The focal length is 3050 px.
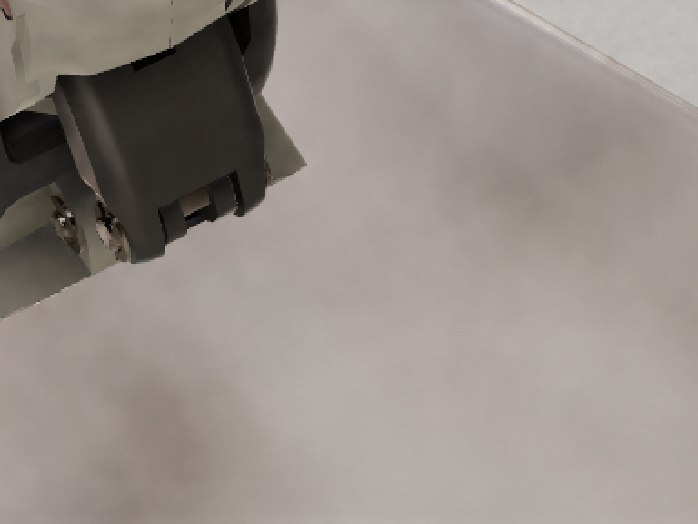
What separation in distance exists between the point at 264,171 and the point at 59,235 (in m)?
0.037

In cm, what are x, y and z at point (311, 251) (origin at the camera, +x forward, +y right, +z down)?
(56.6, -0.7, -0.2)

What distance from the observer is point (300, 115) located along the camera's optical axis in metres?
0.577

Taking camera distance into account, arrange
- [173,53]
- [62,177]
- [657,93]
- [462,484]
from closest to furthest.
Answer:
[173,53] < [62,177] < [462,484] < [657,93]

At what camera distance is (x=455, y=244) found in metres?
0.569

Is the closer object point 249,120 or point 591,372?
point 249,120

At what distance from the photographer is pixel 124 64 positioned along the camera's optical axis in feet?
1.242

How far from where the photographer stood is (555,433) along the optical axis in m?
0.555

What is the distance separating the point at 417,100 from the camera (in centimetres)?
58.0

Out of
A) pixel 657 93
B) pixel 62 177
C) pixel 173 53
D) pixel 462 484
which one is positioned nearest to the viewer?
pixel 173 53

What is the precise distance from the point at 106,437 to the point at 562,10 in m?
0.663

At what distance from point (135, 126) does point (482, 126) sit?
19.6 centimetres

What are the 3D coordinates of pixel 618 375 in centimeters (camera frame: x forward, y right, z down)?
(56.1, 5.0, 2.1)

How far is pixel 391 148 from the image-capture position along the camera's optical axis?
576mm

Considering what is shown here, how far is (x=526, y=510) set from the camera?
54.9 centimetres

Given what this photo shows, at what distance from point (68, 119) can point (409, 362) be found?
177 mm

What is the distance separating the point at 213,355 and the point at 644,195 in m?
0.088

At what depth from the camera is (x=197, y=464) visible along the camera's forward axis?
1.794 ft

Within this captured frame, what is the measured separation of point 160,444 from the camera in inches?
21.57

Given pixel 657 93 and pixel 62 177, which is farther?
pixel 657 93

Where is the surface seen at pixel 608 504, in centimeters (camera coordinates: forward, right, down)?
(55.1, 4.7, 4.4)

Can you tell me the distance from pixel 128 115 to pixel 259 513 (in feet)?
0.550
